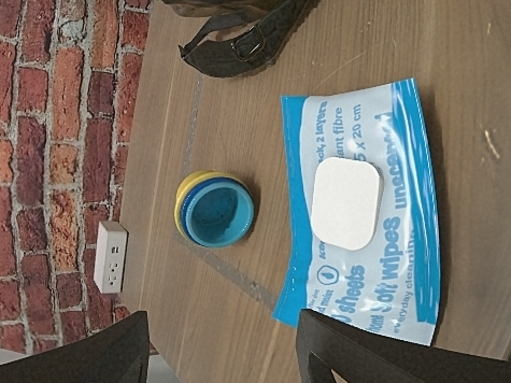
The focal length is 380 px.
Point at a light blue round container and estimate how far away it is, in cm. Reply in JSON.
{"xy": [231, 218], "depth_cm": 42.9}
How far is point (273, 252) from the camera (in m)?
0.380
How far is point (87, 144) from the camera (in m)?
0.756
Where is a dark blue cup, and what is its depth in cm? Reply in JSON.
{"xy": [200, 185], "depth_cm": 38.1}
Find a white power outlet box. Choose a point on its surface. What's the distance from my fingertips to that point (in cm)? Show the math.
Where the fingertips would meet: at (223, 329), depth ≈ 10.5 cm
White power outlet box: at (108, 253), depth ≈ 72.5 cm
Forward = object depth − fingertip depth = 72.5 − 10.5 = 62.0 cm
Right of the fingertips ≈ -20.1 cm
Down from the fingertips ≈ 12.0 cm
Total distance = √(forward² + right² + down²) = √(62.0² + (-20.1)² + 12.0²) = 66.3 cm
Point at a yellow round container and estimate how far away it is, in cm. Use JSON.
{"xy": [184, 192], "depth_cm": 38.6}
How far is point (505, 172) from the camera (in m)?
0.191
